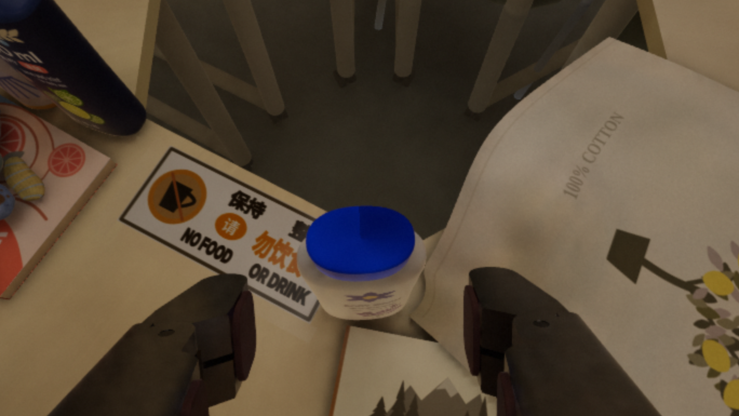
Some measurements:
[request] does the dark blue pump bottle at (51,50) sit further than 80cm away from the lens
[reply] no
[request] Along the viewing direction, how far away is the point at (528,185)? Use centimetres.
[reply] approx. 43.6cm
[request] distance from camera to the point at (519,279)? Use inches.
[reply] approx. 7.8in
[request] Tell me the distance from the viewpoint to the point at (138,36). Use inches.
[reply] approx. 19.8in
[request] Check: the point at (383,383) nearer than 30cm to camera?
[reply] no
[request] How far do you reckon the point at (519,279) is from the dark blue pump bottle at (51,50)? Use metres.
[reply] approx. 0.350m
